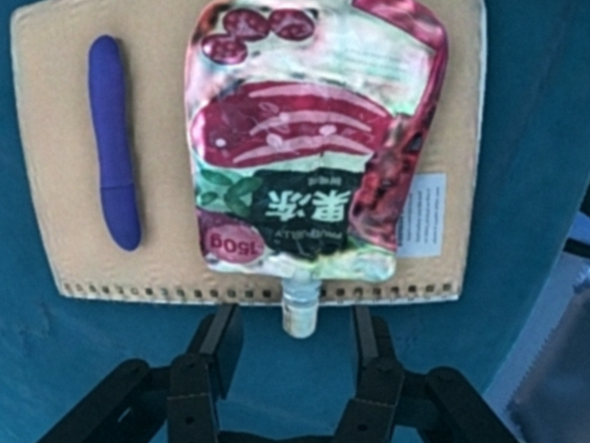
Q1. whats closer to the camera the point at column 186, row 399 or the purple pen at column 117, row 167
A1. point at column 186, row 399

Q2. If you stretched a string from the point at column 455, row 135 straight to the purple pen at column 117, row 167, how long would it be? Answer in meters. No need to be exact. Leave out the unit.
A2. 0.14

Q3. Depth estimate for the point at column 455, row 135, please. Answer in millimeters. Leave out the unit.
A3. 152

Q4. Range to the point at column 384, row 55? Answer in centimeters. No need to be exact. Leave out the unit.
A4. 12

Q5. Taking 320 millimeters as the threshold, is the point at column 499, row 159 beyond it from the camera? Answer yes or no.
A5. No.

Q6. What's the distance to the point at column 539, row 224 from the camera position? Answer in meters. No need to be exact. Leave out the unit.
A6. 0.17

